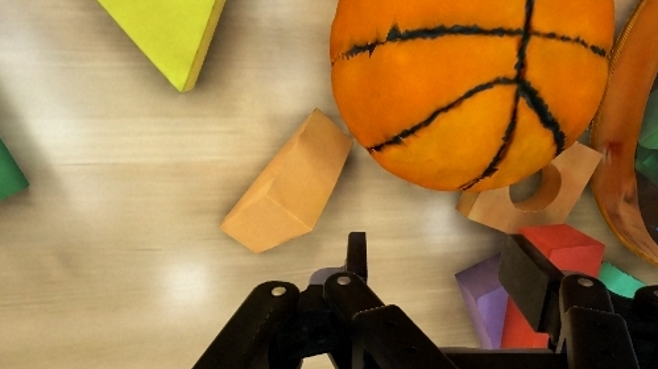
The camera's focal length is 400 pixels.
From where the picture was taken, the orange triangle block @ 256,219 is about 239 millimetres away.
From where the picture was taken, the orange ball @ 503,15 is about 151 millimetres away.
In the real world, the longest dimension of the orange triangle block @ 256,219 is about 100 millimetres.
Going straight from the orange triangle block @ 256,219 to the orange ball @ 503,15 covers 164 millimetres.
